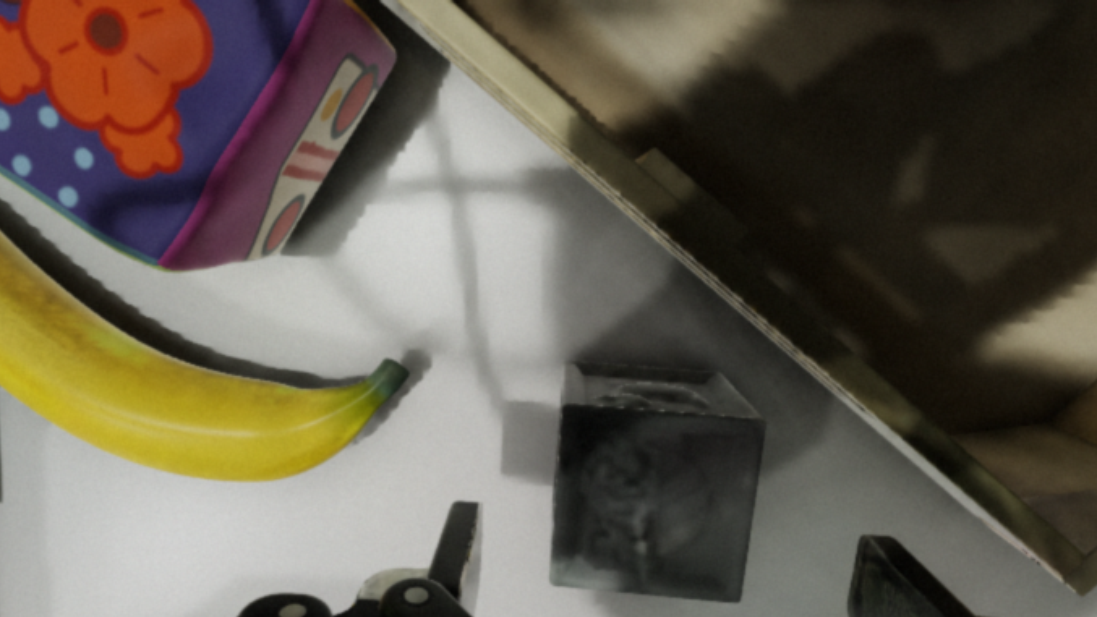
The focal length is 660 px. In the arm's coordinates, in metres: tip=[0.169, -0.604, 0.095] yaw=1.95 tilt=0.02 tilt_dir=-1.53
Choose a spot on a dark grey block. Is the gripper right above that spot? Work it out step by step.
Dark grey block: pixel (689, 442)
Where the gripper would land: (647, 500)
Error right in the picture ≈ 0.010 m
Error up in the picture ≈ 0.017 m
Picture right, in the arm's axes = (cos(yaw), sin(yaw)) = (cos(1.95), sin(1.95)) = (-0.370, 0.929)
Picture up, in the arm's axes = (-sin(yaw), cos(yaw)) = (-0.929, -0.370)
Move = error right × picture right + error up × picture up = 0.010 × (-0.370, 0.929) + 0.017 × (-0.929, -0.370) = (-0.019, 0.003) m
Goal = tip + move = (0.169, -0.604) + (-0.019, 0.003) = (0.150, -0.601) m
Distance to move = √((-0.019)² + 0.003²) = 0.019 m
Lined up (within 0.02 m)? 0.019 < 0.02, so yes
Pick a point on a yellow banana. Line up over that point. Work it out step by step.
Yellow banana: pixel (138, 405)
Where the gripper would land: (647, 500)
Error right in the picture ≈ -0.154 m
Error up in the picture ≈ 0.010 m
Picture right, in the arm's axes = (cos(yaw), sin(yaw)) = (cos(1.95), sin(1.95)) = (-0.370, 0.929)
Picture up, in the arm's axes = (-sin(yaw), cos(yaw)) = (-0.929, -0.370)
Move = error right × picture right + error up × picture up = -0.154 × (-0.370, 0.929) + 0.010 × (-0.929, -0.370) = (0.048, -0.147) m
Goal = tip + move = (0.169, -0.604) + (0.048, -0.147) = (0.217, -0.751) m
Distance to move = √(0.048² + (-0.147)²) = 0.155 m
Lined up to begin with (within 0.02 m)? 0.155 ≥ 0.02, so no
